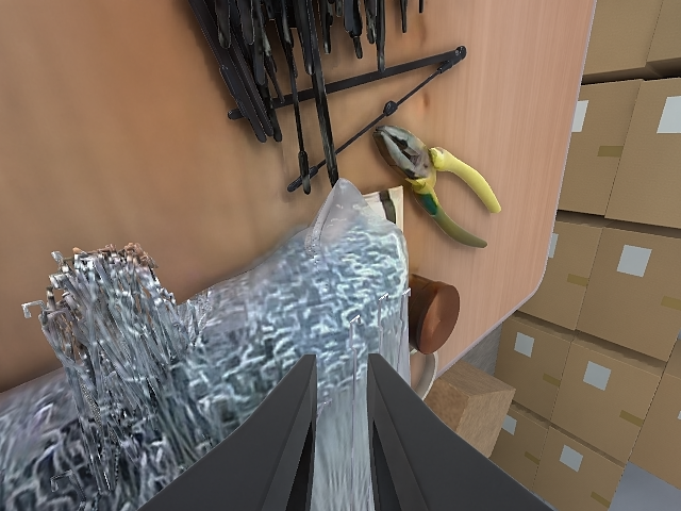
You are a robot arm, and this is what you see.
Depth check: is the thin black rod seen at <377, 28> in front of the pliers seen at <421, 186> from the camera's point of view? Yes or no? yes
Which of these is closer to the viewer: the spot at <202, 338> or the spot at <356, 262>? Pretty sure it's the spot at <202, 338>.
Seen from the camera, which is farther off, the spot at <415, 316> or the spot at <387, 345>? That would be the spot at <415, 316>.
Would you say the spot at <194, 12> sits under 70 millimeters away from the camera? Yes or no? no
What's the z-distance of the spot at <205, 1> from the camera? The spot at <205, 1> sits about 129 millimeters away.
